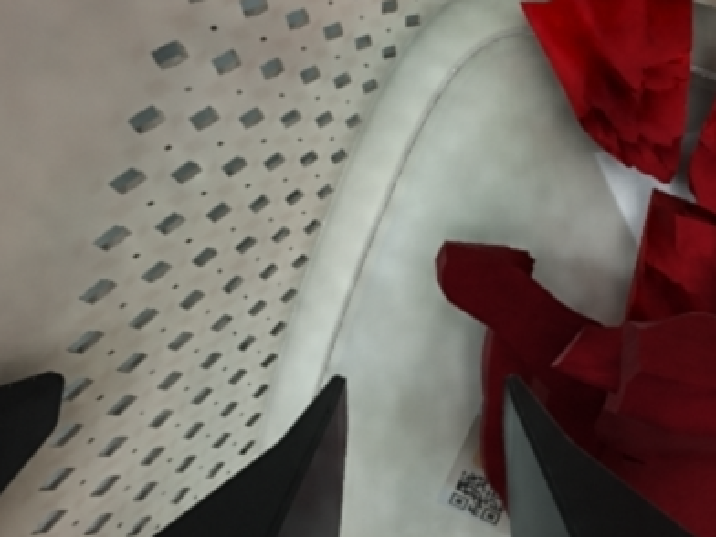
Compute the distance from the fingertips to point 685,311. Measure in mm. Digits only.
81
How much should the claw move across and up or down to aim at point 247,276? Measure in mm.
left: 52, up: 11
How far does the hand have to reach forward to get level with point 247,276? Measure in mm. Digits only.
62
